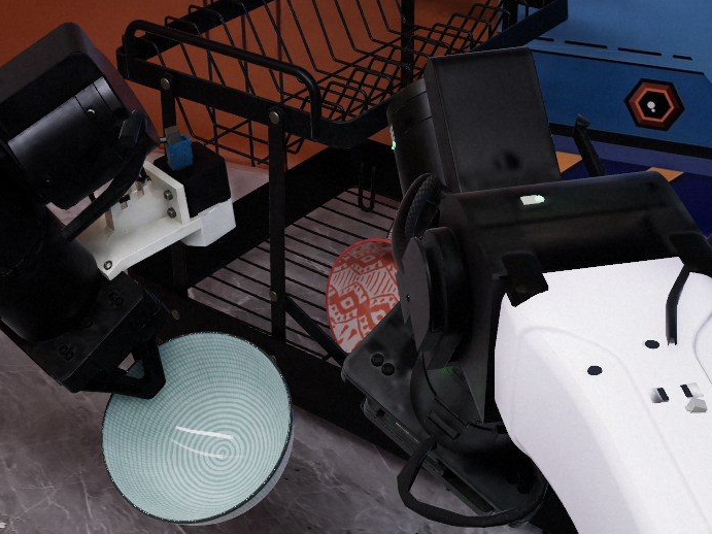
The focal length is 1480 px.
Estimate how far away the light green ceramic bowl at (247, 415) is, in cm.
82.4
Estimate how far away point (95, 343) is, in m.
0.76
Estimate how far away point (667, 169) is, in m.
1.24
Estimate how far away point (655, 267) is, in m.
0.43
